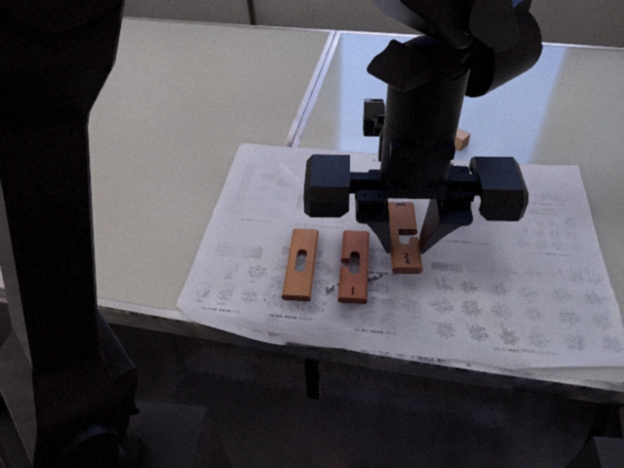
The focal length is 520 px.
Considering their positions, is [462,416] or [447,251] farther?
[462,416]

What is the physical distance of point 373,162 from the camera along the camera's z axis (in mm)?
656

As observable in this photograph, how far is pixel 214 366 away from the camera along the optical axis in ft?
4.105

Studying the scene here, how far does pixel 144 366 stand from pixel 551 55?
107.4 cm

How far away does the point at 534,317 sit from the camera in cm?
49.5

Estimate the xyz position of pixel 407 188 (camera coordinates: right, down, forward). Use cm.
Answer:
(7.7, -3.7, 42.6)

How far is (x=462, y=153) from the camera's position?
665 millimetres

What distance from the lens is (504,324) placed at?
1.610 ft

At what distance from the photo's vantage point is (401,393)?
3.884 ft

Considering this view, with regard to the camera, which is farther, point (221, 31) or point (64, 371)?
point (221, 31)

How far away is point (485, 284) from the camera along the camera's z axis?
1.715ft

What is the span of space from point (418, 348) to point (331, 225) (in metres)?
0.174

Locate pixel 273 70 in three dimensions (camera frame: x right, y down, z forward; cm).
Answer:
(-6.0, -25.5, 81.8)

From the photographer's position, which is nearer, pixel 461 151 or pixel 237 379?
pixel 461 151

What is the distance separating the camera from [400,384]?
119.9 centimetres

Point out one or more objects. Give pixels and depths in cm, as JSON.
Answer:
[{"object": "brown slotted wooden block", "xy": [398, 214], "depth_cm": 54.0}]

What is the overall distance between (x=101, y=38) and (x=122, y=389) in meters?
0.208

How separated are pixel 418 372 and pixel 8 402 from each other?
32.9 cm
